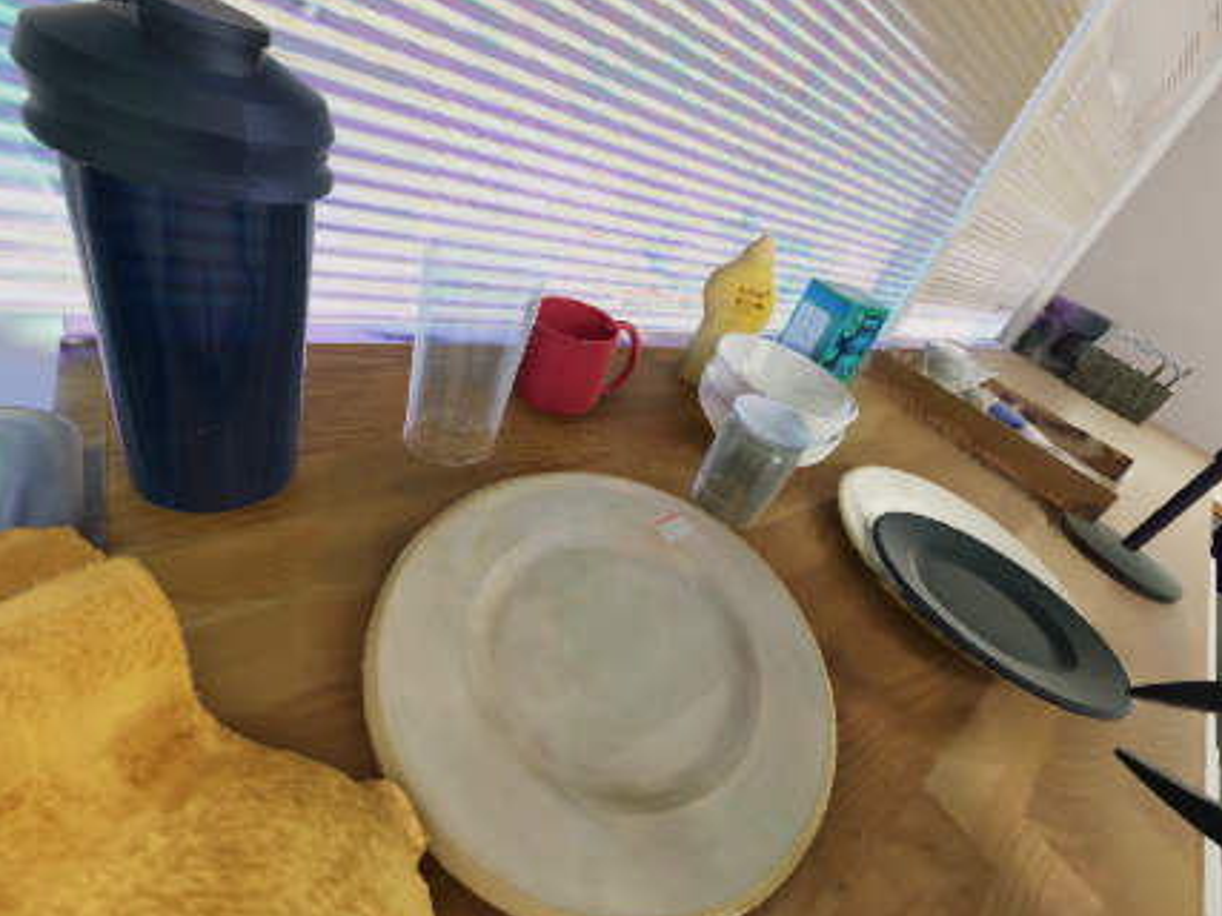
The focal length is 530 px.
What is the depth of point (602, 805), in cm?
23.4
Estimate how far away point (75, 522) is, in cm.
25.1
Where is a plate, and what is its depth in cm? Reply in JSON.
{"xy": [622, 737], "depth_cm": 26.7}
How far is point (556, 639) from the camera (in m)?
0.295
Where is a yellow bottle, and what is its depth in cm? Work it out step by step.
Location: (731, 299)
Endpoints: (701, 296), (766, 322)
Apparent size = √((766 − 701)² + (322 − 296)²) = 70 px
Actual size ≈ 7.9 cm
Distance = focal length × actual size / apparent size = 530 × 7.9 / 70 = 59.8 cm
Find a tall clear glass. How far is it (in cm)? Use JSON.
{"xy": [473, 339], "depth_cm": 32.1}
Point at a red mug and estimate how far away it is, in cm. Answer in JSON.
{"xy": [568, 342], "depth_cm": 43.1}
